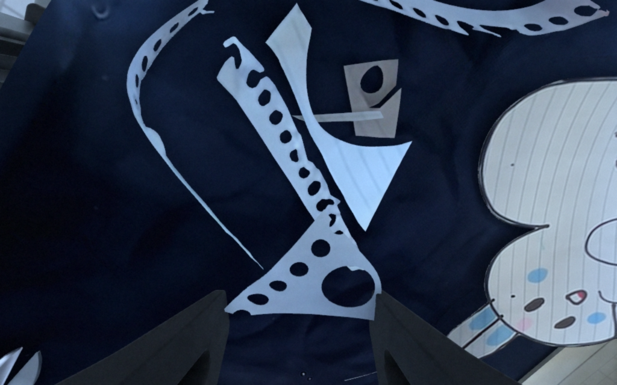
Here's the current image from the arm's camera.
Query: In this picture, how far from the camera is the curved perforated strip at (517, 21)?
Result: roughly 4.0 inches
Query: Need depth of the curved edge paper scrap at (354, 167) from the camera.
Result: roughly 4.8 inches
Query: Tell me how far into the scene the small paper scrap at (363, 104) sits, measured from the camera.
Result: roughly 4.4 inches
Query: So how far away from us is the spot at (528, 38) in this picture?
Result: roughly 4.5 inches
